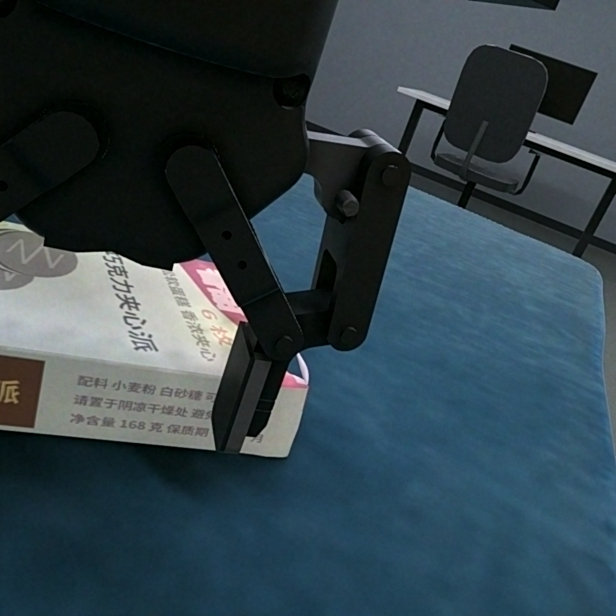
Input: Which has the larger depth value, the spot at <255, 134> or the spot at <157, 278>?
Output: spot at <157, 278>
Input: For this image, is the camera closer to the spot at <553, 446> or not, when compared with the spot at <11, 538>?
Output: Nope
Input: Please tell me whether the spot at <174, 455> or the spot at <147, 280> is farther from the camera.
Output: spot at <147, 280>
